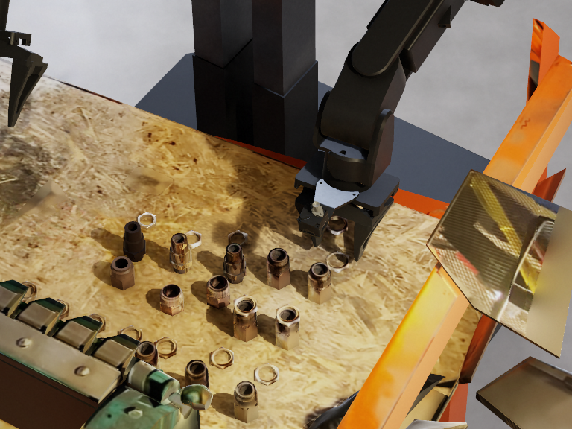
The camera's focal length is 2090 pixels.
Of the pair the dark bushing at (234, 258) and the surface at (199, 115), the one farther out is the surface at (199, 115).
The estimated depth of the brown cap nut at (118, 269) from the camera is two hundred thirty-three centimetres.
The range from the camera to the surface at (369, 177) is two hundred twenty-five centimetres.
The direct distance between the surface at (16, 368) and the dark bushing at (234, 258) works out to thirty-seven centimetres.
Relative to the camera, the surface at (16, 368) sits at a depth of two hundred three centimetres.
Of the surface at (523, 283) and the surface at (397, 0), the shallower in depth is the surface at (523, 283).
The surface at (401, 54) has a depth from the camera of two hundred twenty-six centimetres.
